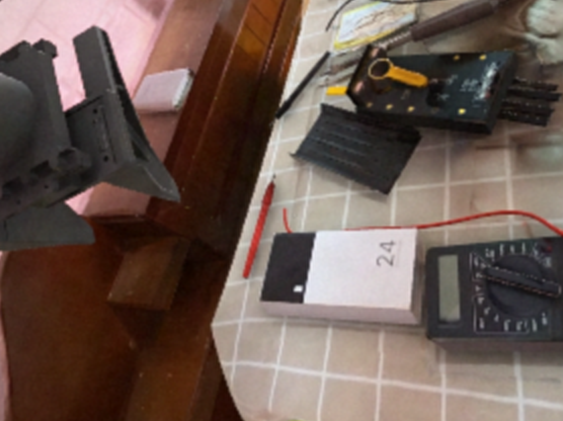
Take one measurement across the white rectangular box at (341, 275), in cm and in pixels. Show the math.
True size ≈ 6.8 cm
Edge pixels: (339, 319), (345, 230)
Apparent size = √((345 − 339)² + (319 − 230)²) = 89 px
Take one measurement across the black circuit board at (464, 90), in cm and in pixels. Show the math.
True size ≈ 17.8 cm
Edge pixels: (348, 86), (560, 95)
Apparent size = √((560 − 348)² + (95 − 86)²) = 212 px
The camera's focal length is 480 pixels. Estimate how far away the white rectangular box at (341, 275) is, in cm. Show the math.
Depth = focal length × true size / apparent size = 480 × 6.8 / 89 = 36.7 cm
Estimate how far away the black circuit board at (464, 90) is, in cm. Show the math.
Depth = focal length × true size / apparent size = 480 × 17.8 / 212 = 40.3 cm
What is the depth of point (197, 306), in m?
0.685
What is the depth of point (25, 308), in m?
0.572
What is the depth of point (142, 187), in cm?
29.4
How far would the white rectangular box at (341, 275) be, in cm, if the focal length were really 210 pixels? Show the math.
Depth = focal length × true size / apparent size = 210 × 6.8 / 89 = 16.0 cm
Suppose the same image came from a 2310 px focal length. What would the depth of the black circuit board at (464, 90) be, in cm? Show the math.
Depth = focal length × true size / apparent size = 2310 × 17.8 / 212 = 194.0 cm
